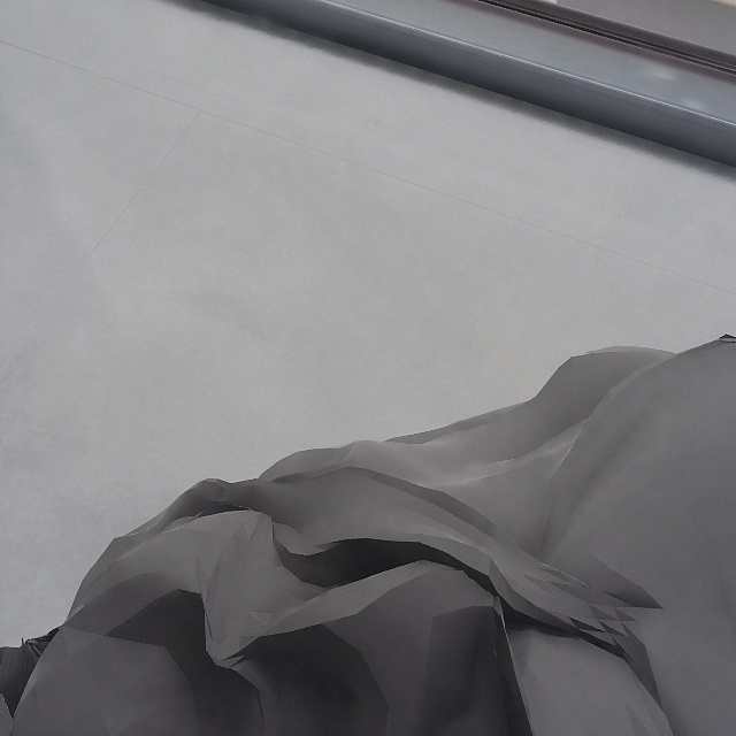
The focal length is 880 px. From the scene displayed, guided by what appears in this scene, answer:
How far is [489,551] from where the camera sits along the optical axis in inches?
4.35

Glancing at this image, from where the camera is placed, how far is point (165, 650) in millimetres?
115

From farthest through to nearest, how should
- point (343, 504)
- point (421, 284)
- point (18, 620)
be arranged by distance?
point (421, 284), point (18, 620), point (343, 504)

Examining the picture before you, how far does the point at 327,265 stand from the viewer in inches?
31.44

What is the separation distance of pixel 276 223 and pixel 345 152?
4.33 inches

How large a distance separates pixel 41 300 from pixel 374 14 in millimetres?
448

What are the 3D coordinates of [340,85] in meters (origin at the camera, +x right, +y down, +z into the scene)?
(-0.028, -0.296, 0.917)

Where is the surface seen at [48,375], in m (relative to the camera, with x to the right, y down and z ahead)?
(-0.271, 0.006, 0.744)

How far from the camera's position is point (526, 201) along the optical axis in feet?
2.736

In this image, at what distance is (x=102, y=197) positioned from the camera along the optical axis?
0.842 meters

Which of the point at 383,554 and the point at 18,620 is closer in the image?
the point at 383,554

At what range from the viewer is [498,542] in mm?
112

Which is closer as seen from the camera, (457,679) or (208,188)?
(457,679)

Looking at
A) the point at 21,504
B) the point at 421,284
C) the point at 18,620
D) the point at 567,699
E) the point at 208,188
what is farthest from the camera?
the point at 208,188

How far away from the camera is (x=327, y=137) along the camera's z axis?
2.881 feet

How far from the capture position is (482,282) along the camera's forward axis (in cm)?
78.7

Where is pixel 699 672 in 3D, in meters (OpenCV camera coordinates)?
(0.038, 0.034, 0.099)

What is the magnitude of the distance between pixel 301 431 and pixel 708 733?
2.059 feet

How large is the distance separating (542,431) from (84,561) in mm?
573

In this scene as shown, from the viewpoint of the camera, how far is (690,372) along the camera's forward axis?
0.140m

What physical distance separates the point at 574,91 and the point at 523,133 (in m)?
0.064

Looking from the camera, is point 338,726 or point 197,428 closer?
point 338,726
